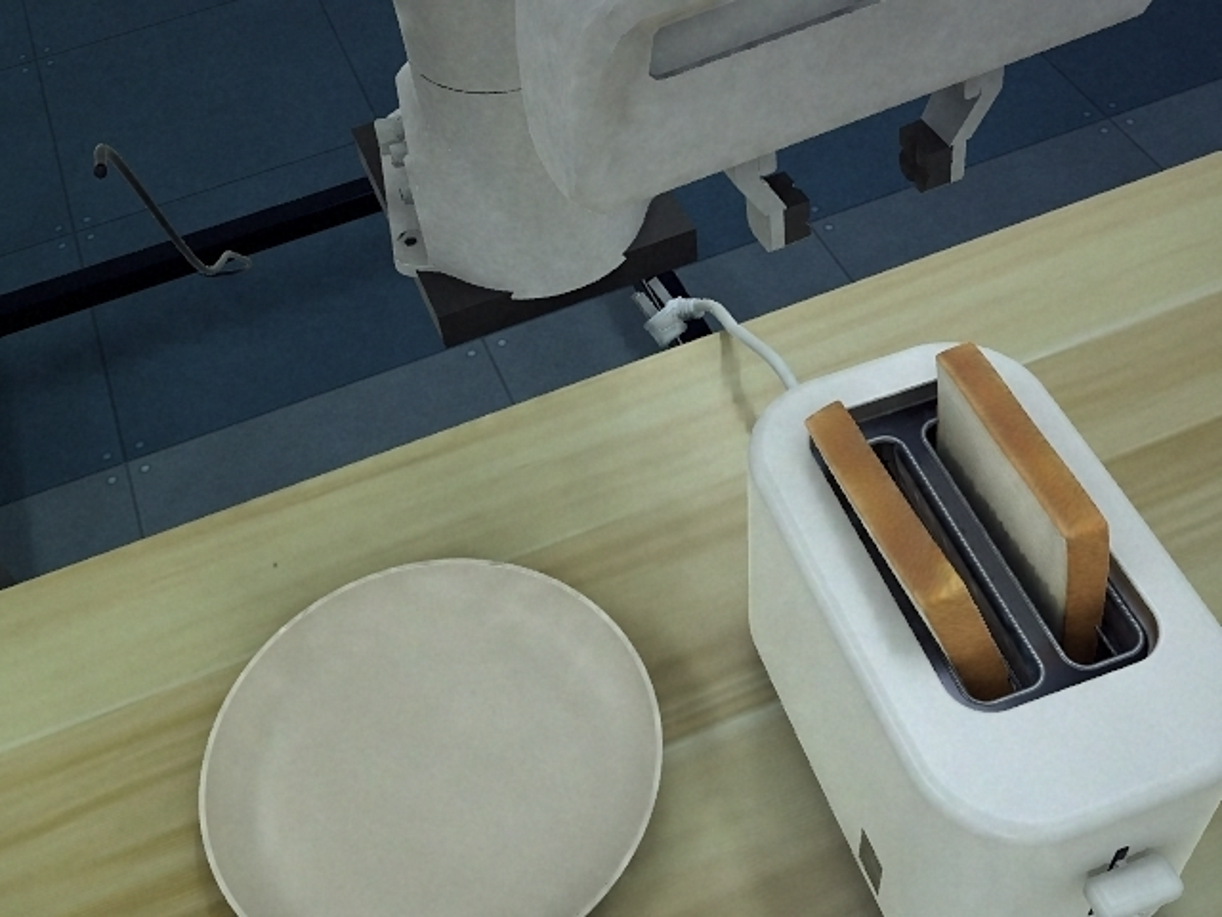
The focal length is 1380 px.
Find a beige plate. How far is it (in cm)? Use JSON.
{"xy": [514, 791], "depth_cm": 65.7}
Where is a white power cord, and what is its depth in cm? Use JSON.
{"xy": [785, 379], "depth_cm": 73.3}
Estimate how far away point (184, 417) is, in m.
1.803
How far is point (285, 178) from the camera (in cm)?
208.9
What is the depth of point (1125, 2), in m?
0.421
